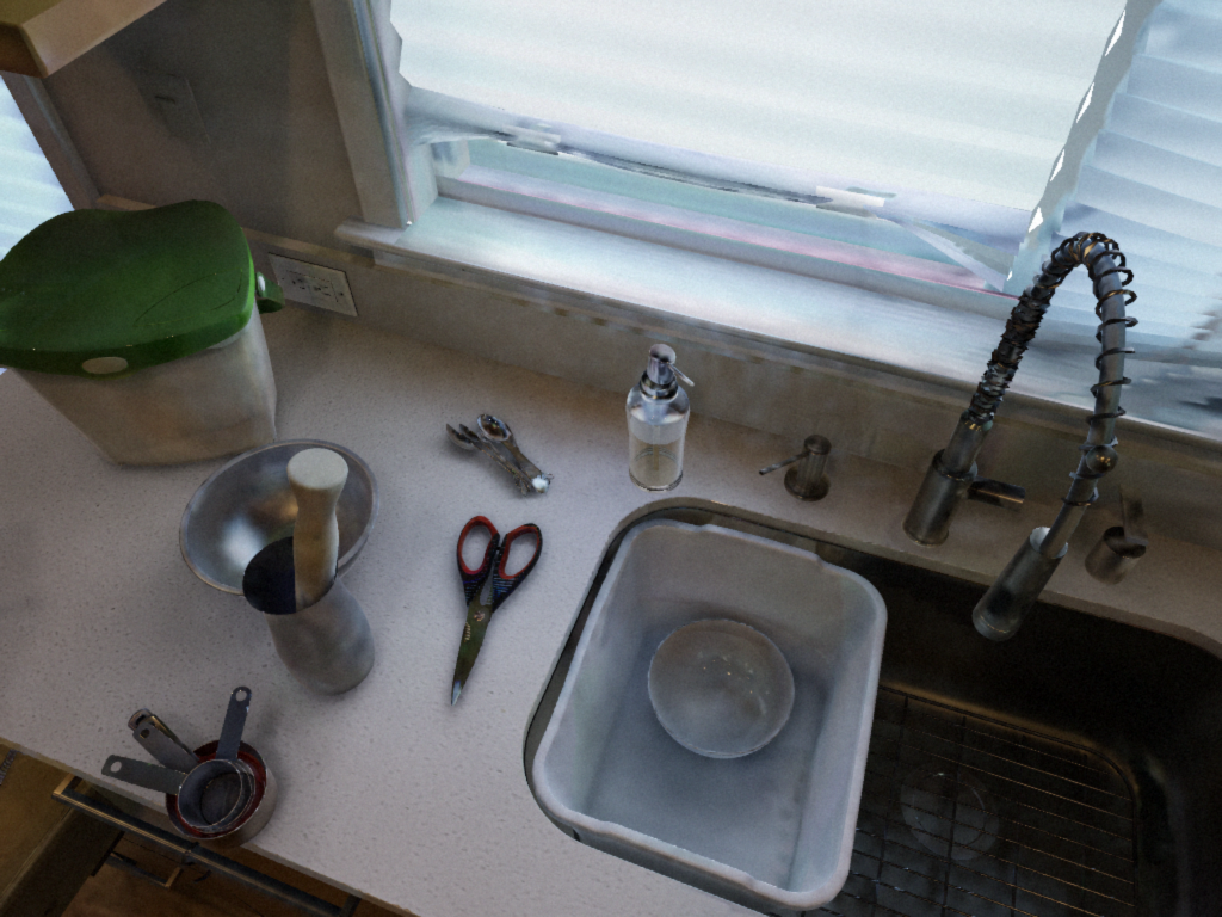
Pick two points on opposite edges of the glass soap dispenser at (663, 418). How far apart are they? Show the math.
Real span: about 6.5 cm
Edge pixels: (626, 414), (687, 422)
Span in the image = sqrt((687 - 626)^2 + (422 - 414)^2) = 62 px
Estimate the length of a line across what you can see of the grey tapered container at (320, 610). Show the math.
Real span: about 7.6 cm
Edge pixels: (272, 638), (350, 593)
Span in the image = sqrt((350 - 272)^2 + (638 - 593)^2) = 90 px
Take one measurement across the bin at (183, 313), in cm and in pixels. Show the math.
Real span: about 28.8 cm
Edge pixels: (142, 210), (142, 465)
Span in the image = 465 - 210 = 255 px
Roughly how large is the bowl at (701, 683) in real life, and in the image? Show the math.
Real span: about 16.6 cm
Edge pixels: (688, 622), (753, 752)
Span in the image = sqrt((753 - 688)^2 + (752 - 622)^2) = 145 px
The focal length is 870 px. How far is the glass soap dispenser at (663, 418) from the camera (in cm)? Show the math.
Depth = focal length * real span / span in the image = 870 * 6.5 / 62 = 91.2 cm
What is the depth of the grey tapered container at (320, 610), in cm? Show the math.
Depth = focal length * real span / span in the image = 870 * 7.6 / 90 = 73.5 cm
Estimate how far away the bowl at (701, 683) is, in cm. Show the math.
Depth = focal length * real span / span in the image = 870 * 16.6 / 145 = 99.6 cm
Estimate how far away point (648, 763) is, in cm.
102.4
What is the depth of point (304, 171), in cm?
104.1
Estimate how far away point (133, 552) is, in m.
0.949
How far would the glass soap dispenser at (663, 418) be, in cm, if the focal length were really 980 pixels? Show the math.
Depth = focal length * real span / span in the image = 980 * 6.5 / 62 = 102.7 cm
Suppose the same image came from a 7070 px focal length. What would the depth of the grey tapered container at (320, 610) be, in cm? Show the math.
Depth = focal length * real span / span in the image = 7070 * 7.6 / 90 = 597.0 cm
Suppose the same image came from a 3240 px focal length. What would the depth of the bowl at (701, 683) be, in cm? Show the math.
Depth = focal length * real span / span in the image = 3240 * 16.6 / 145 = 370.9 cm
